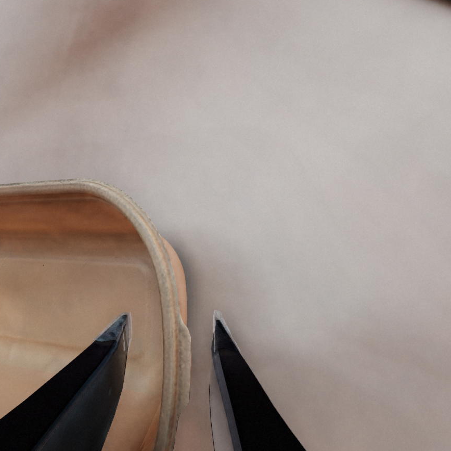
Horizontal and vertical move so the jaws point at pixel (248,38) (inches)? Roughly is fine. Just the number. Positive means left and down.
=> -1, -4
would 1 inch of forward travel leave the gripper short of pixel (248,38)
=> Yes
